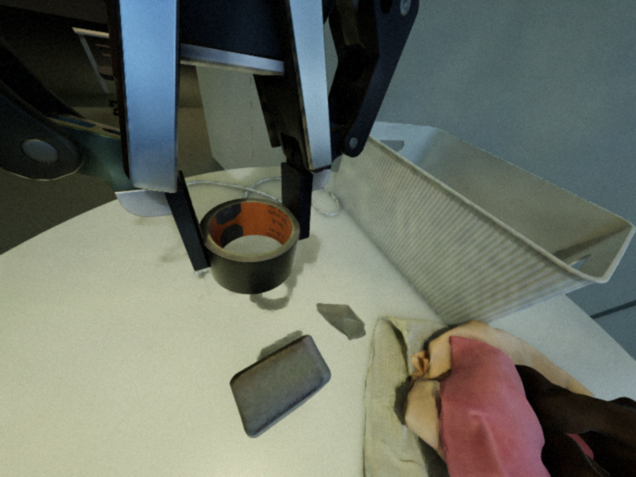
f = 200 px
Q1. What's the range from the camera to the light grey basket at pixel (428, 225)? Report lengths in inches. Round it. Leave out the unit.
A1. 11

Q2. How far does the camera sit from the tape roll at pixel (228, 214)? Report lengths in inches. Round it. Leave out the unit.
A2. 4

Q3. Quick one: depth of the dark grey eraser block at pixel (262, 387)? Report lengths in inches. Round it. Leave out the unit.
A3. 4

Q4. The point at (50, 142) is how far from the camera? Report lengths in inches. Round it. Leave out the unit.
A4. 2

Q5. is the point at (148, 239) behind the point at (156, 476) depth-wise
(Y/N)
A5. Y.

